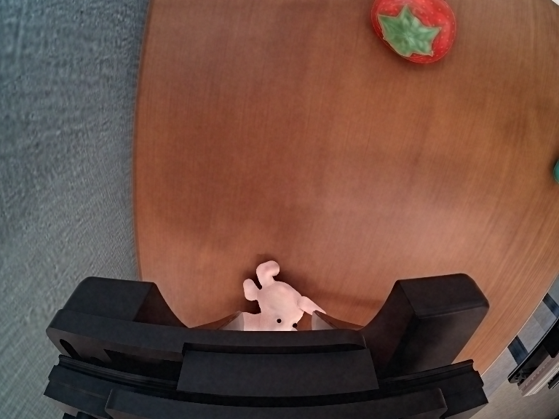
Could you estimate how far the surface at (153, 272) is from the camera? Answer in a sentence.
I'd say 0.205 metres.
Could you estimate how far the surface at (328, 5) is from the camera? Tell me briefly.
Roughly 0.124 metres.
At what distance from the camera does the surface at (19, 342) appear? Tell me briefly.
0.086 metres, roughly.
Compute the depth of the surface at (39, 76) in camera coordinates. Tell me briefly.
About 0.081 metres.
How far back from the lens is the surface at (79, 401)? Answer in a sentence.
It's 0.032 metres away.
Tell me how far into the scene the surface at (535, 281) sits, measured from the camera. Tell me briefly.
Estimated at 0.183 metres.
What is the distance between the camera and the surface at (68, 165)? Answer in a sentence.
The surface at (68, 165) sits about 0.118 metres away.
Report the point-to-point distance between the surface at (19, 342) and the surface at (39, 76). Answer in a sentence.
I'd say 0.126 metres.
